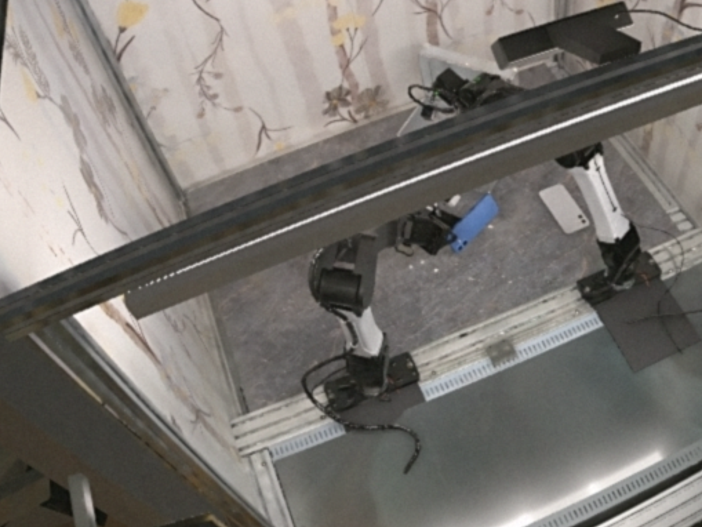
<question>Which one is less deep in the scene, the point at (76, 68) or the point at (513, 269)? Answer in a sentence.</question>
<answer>When the point at (76, 68) and the point at (513, 269) are compared by distance to the camera, the closer is the point at (76, 68).</answer>
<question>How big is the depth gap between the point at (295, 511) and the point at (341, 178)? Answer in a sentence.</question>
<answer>The distance from the camera to the point at (295, 511) minus the distance to the point at (341, 178) comes out to 0.77 m.</answer>
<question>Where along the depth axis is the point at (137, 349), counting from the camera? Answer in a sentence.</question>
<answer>The estimated depth of the point at (137, 349) from the camera is 1.05 m.</answer>
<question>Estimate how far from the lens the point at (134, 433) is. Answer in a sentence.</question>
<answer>The scene depth at the point at (134, 433) is 0.88 m.</answer>
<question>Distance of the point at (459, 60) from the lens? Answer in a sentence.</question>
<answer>The point at (459, 60) is at a depth of 1.67 m.</answer>
